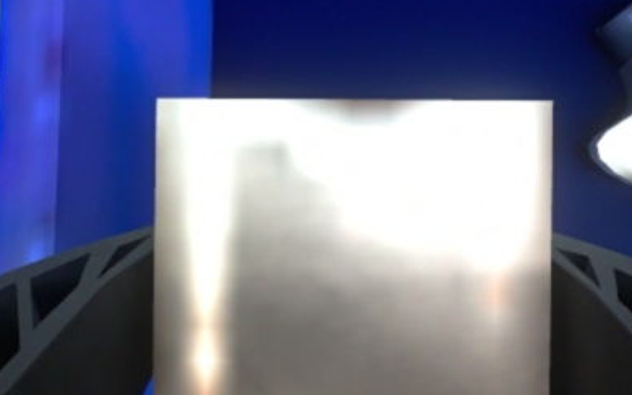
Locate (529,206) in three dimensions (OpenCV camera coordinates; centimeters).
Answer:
(3.5, 0.1, 8.7)

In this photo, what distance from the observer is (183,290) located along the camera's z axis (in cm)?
9.2

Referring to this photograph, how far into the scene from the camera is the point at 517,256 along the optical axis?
87mm

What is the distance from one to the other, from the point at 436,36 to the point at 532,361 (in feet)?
0.729

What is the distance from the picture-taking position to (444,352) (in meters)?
0.088

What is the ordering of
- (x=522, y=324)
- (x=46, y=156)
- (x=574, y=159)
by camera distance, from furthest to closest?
(x=574, y=159) → (x=46, y=156) → (x=522, y=324)

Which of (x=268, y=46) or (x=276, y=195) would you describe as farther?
(x=268, y=46)

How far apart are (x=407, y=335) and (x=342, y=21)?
8.81 inches

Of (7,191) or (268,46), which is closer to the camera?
(7,191)

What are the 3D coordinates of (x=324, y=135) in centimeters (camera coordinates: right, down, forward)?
(0.2, -1.1, 9.0)

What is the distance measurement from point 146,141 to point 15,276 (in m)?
0.132

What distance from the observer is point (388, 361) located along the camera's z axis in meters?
0.089

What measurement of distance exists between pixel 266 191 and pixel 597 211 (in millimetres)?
237

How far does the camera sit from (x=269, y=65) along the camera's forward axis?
0.926ft

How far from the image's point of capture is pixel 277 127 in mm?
91

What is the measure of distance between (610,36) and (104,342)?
0.267m

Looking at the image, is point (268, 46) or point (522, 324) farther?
point (268, 46)

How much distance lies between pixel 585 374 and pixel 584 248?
0.026 metres

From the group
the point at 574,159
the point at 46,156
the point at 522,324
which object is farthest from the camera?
the point at 574,159

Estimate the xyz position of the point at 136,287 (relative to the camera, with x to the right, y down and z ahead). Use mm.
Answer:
(-30, 15, 91)

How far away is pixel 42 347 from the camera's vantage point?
70 mm

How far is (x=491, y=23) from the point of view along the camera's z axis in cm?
27.5

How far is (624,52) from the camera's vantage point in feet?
0.833
